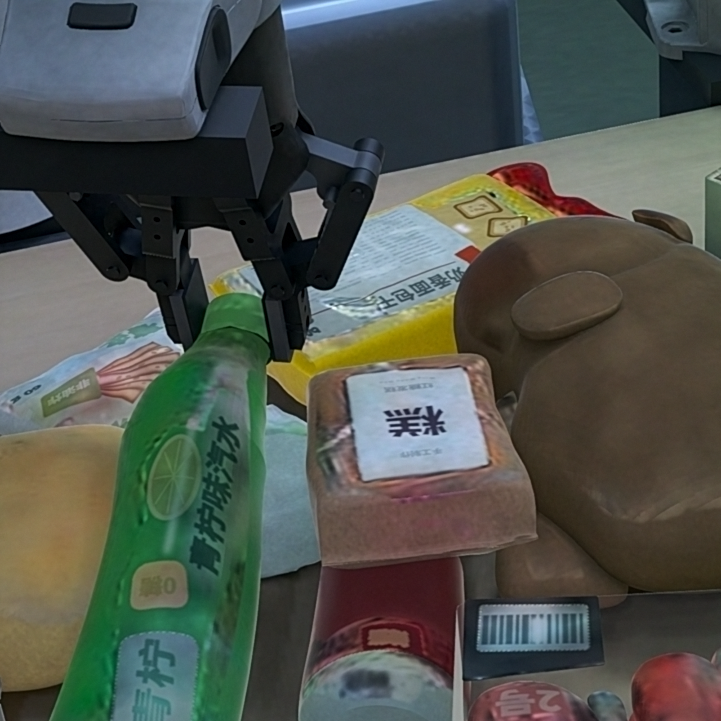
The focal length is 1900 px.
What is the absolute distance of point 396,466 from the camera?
0.68 m

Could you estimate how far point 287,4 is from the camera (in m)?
1.20

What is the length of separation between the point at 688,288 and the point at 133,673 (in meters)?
0.28

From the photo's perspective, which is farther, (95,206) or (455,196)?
(455,196)

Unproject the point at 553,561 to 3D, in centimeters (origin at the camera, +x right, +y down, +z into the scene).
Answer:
(7.3, 7.6, 72.0)

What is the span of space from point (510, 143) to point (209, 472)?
0.63 meters

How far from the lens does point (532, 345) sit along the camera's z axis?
2.547 feet

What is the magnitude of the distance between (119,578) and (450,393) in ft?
0.48

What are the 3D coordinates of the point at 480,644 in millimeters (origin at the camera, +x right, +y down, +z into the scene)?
(40, 94, 631)

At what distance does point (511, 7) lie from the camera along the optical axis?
1224 millimetres

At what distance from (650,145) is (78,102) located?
54.5cm

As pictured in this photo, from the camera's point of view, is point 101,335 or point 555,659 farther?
point 101,335

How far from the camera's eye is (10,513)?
0.73 metres

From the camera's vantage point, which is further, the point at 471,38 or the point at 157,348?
the point at 471,38

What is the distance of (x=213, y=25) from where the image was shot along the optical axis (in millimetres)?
584

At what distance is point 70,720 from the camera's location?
0.64 meters

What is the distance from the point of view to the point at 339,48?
3.930 feet
